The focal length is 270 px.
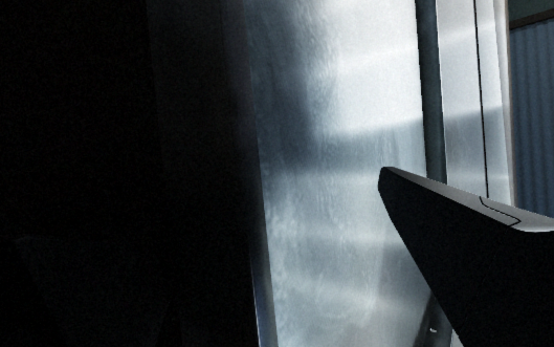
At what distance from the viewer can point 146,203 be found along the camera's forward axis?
2.87 inches

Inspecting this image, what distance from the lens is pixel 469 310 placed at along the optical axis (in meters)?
0.076

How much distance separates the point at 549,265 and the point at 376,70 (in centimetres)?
20.6

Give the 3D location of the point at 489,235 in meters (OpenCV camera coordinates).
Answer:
(0.049, 0.014, 0.067)

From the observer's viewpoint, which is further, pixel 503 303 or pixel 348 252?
pixel 348 252

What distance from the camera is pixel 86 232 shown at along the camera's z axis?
58 mm

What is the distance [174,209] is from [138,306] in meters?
0.024

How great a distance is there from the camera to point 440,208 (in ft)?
0.265

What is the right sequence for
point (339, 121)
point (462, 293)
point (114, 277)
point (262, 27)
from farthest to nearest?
point (339, 121)
point (262, 27)
point (462, 293)
point (114, 277)

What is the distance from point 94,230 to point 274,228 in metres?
0.066

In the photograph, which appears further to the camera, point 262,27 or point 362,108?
point 362,108

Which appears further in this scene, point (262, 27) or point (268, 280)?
point (262, 27)

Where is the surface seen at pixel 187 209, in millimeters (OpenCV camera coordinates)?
(-23, 9, 68)

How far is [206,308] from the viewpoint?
6.8cm

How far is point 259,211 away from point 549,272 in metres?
0.057

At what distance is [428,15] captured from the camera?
14.60 inches

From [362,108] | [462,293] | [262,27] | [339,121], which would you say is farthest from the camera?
[362,108]

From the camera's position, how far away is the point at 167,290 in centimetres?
7.9

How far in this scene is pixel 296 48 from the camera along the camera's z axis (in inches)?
5.03

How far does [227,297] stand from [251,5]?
10.2 cm

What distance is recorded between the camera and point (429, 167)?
398 millimetres

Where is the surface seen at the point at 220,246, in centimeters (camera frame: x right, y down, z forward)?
(-1.4, 1.7, 6.4)

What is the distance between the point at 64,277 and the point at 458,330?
0.096 meters
